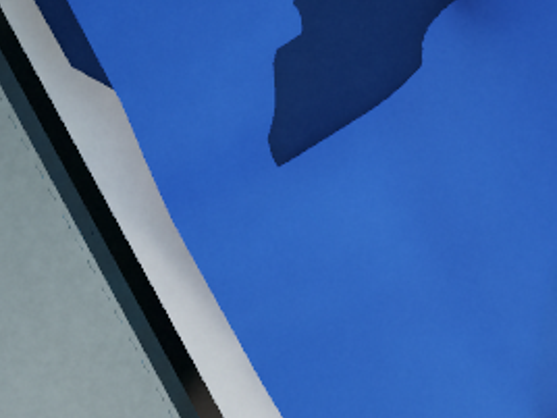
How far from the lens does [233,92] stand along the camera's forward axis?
0.188 meters

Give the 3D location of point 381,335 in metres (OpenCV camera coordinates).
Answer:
(0.018, 0.022, 0.214)

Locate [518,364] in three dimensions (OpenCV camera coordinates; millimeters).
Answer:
(41, 27, 215)

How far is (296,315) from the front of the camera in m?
0.213

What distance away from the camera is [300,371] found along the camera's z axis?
0.213 meters

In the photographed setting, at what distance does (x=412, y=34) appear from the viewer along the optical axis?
0.194 meters

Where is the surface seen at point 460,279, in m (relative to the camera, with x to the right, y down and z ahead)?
(0.031, 0.012, 0.214)

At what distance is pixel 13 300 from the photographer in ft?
1.938

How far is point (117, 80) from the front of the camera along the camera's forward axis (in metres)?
0.181

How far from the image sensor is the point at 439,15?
7.63 inches

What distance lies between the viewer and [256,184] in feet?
0.665

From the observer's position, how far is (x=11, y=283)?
1.938ft
